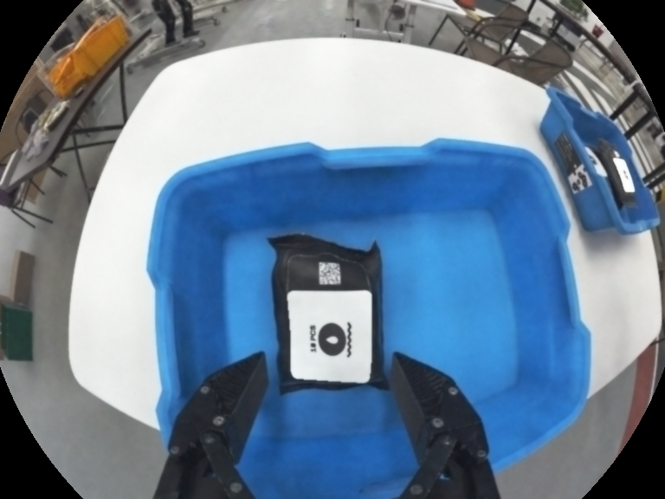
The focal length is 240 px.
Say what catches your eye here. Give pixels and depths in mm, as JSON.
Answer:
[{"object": "side table", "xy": [110, 127], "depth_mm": 608}, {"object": "black packet", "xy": [313, 351], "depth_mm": 155}, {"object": "chair", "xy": [539, 74], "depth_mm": 755}, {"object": "blue bin", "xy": [568, 149], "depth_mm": 208}]

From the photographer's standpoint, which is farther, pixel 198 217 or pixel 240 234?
pixel 240 234

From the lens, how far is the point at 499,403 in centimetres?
15.1

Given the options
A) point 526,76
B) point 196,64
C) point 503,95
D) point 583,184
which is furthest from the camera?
point 526,76

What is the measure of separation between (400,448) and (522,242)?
0.20m

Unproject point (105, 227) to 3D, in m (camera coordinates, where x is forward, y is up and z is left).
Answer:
(0.217, 0.029, 0.296)

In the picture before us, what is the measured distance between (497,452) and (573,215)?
325 millimetres

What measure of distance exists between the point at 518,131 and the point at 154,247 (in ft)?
1.48

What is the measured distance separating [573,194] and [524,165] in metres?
0.20

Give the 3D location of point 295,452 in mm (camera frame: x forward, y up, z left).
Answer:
(140, -156, 28)

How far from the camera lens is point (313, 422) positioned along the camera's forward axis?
0.17 m

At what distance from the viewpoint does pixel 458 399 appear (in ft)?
0.28

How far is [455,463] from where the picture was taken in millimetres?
61

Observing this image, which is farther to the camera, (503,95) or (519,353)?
(503,95)

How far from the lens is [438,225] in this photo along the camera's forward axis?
8.37 inches

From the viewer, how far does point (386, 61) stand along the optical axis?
0.958 feet

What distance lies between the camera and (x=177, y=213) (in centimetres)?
14.8

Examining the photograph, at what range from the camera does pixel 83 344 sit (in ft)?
0.57
